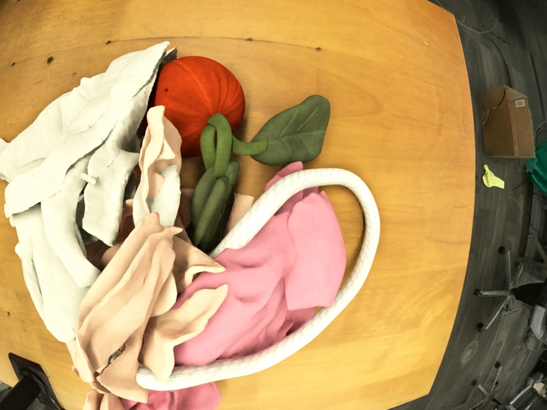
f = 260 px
(1) camera to the red vegetable located at (213, 108) longer than camera to the white cloth located at (101, 145)? Reply YES or NO.
Solution: YES
(2) How far does the camera sit from the white rope located at (312, 177)? (in cm)
Solution: 18.7
(3) What depth would a depth sensor at the camera report for the point at (415, 177)? (in cm)
Solution: 24.8
